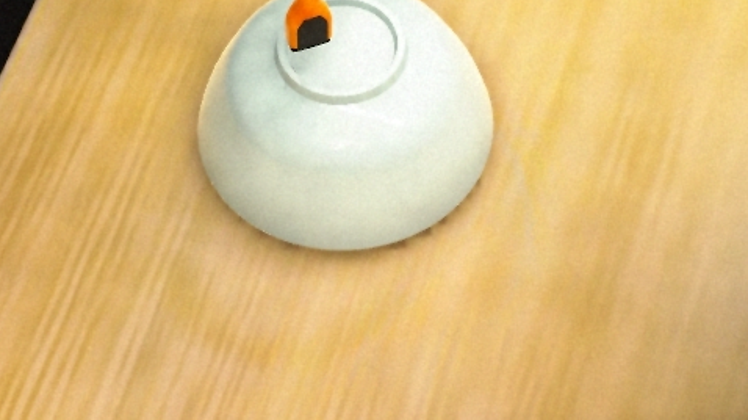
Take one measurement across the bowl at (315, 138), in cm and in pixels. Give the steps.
Physical size ≈ 12.0 cm
Edges: (245, 219), (442, 22)
Size in the image = √((442 − 245)² + (219 − 22)²) = 279 px
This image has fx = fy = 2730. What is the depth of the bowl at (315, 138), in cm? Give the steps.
Distance = focal length × physical size / size in the image = 2730 × 12.0 / 279 = 117.4 cm
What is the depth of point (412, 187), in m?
1.158
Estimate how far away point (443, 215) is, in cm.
117.5
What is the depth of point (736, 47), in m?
1.229
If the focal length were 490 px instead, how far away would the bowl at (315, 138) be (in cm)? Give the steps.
Distance = focal length × physical size / size in the image = 490 × 12.0 / 279 = 21.1 cm
